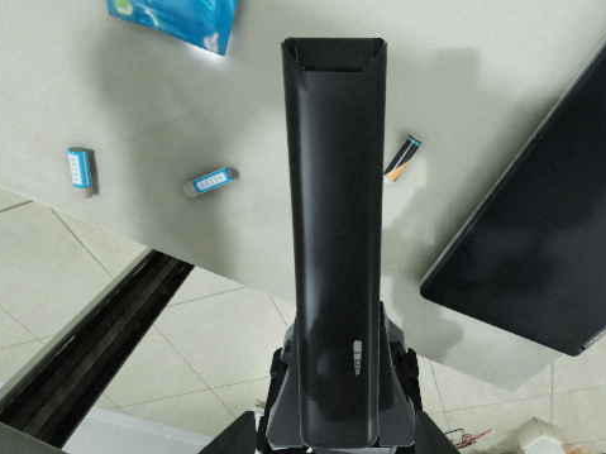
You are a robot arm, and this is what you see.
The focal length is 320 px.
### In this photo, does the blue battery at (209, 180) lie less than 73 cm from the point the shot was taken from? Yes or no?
yes

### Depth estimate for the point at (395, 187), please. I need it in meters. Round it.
The depth of the point at (395, 187) is 0.31 m.

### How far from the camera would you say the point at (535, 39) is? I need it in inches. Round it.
The point at (535, 39) is at a depth of 9 in.

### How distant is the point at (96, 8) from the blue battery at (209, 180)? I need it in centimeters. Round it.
The estimated distance from the point at (96, 8) to the blue battery at (209, 180) is 15 cm.

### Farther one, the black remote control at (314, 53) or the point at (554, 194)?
Between the point at (554, 194) and the black remote control at (314, 53), the one that lies farther from the camera is the point at (554, 194).

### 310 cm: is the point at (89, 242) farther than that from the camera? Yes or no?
no

